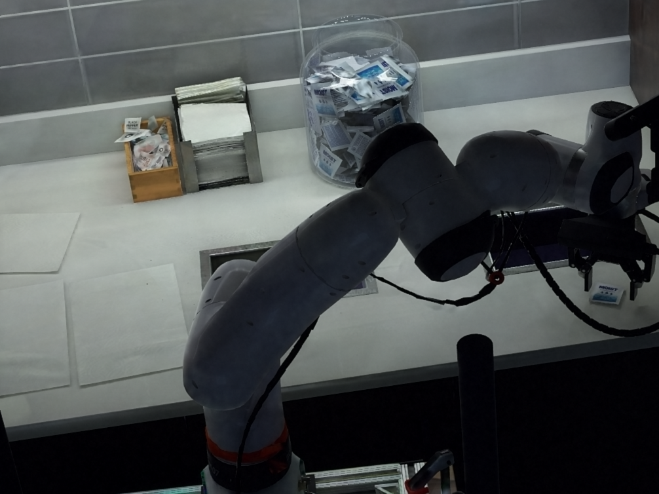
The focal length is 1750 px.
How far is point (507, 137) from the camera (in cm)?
230.1
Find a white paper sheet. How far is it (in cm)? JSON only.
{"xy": [105, 342], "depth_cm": 282.9}
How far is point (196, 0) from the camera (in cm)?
314.5
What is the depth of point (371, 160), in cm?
226.8
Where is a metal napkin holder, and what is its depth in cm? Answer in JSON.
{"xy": [190, 169], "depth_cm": 313.5}
